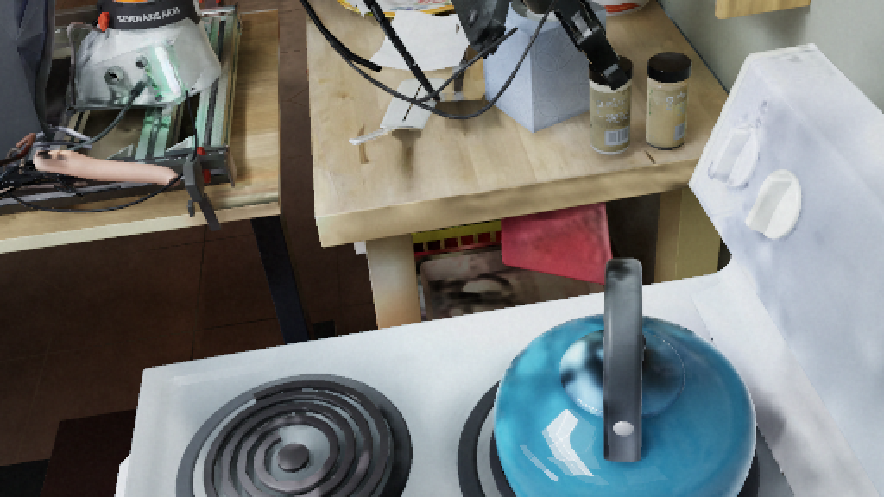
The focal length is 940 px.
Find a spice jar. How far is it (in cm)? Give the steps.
Location: (603, 106)
Edge pixels: (590, 117), (630, 117)
Span in pixels = 630 - 590 = 40 px
Actual span ~ 4.5 cm
Distance from the camera = focal length * actual span / span in pixels = 940 * 4.5 / 40 = 105.8 cm
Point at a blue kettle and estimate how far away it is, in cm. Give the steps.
Location: (556, 440)
Edge pixels: (502, 377), (741, 377)
Span in pixels = 741 - 502 = 239 px
Actual span ~ 18.0 cm
Distance from the camera = focal length * actual span / span in pixels = 940 * 18.0 / 239 = 70.8 cm
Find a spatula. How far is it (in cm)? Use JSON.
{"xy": [396, 116], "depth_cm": 123.3}
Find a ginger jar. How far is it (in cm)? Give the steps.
Location: (663, 123)
Edge pixels: (647, 112), (687, 114)
Span in pixels = sqrt((687 - 647)**2 + (114 - 112)**2) = 40 px
Actual span ~ 4.5 cm
Distance from the camera = focal length * actual span / span in pixels = 940 * 4.5 / 40 = 105.8 cm
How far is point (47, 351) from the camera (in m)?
2.318
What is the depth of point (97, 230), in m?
1.196
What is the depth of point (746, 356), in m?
0.845
